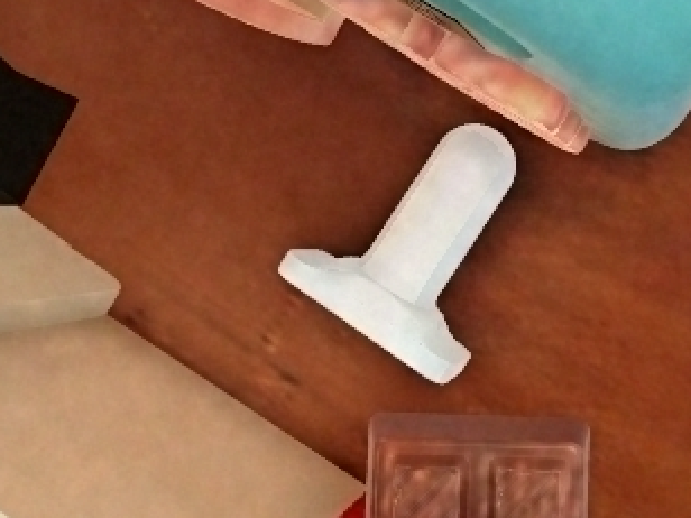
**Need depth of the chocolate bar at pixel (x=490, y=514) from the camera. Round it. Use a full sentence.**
The z-distance from the camera to the chocolate bar at pixel (x=490, y=514) is 0.11 m.

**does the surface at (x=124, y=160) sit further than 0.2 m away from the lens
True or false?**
true

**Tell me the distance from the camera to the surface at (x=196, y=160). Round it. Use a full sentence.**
From the lens, the surface at (x=196, y=160) is about 0.23 m away.

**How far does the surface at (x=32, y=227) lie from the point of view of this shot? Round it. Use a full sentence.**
The picture puts the surface at (x=32, y=227) at a depth of 0.24 m.

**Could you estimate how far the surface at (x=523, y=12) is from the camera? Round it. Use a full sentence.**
Measured from the camera, the surface at (x=523, y=12) is 0.07 m away.

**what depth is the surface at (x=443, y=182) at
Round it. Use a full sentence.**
From where the picture was taken, the surface at (x=443, y=182) is about 0.19 m away.

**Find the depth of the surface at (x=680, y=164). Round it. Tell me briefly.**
The scene depth at the surface at (x=680, y=164) is 0.19 m.

